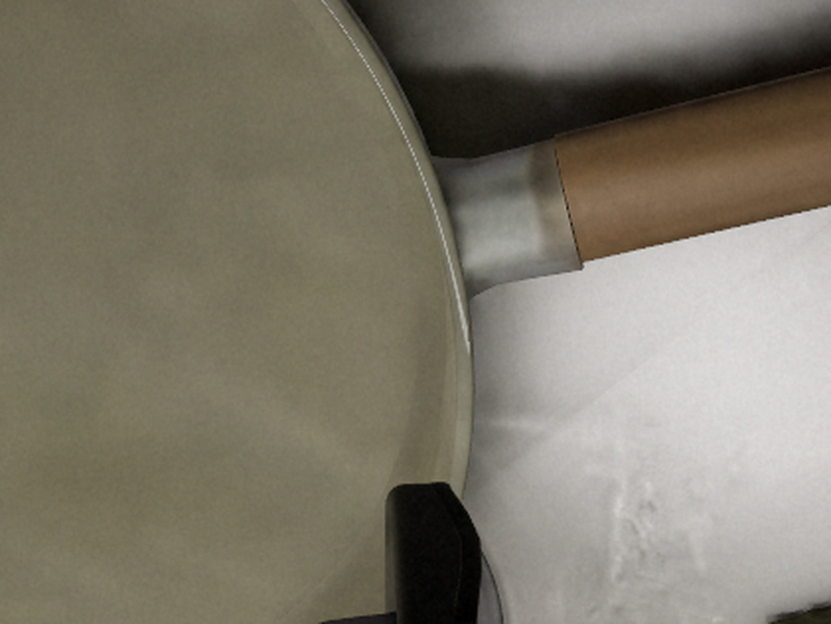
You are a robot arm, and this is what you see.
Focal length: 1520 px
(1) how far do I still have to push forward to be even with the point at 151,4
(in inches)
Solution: about 9.6 in
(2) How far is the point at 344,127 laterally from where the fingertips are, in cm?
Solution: left 3.4 cm
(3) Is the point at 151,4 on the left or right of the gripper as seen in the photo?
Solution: left
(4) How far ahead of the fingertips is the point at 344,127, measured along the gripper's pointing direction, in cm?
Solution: about 23.1 cm
